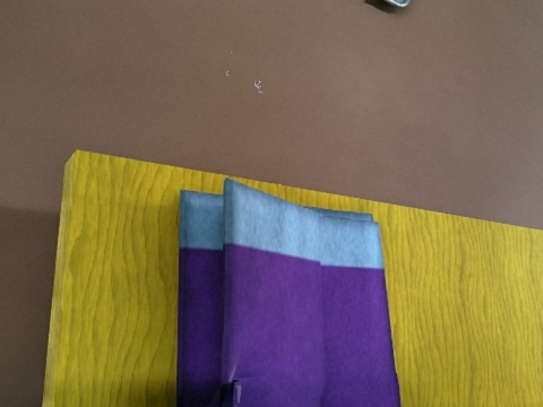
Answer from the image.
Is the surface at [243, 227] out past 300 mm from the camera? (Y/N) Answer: N
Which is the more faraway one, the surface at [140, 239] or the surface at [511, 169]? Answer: the surface at [511, 169]
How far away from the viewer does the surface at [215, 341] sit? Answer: 189 mm
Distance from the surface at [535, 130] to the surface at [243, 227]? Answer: 480 mm
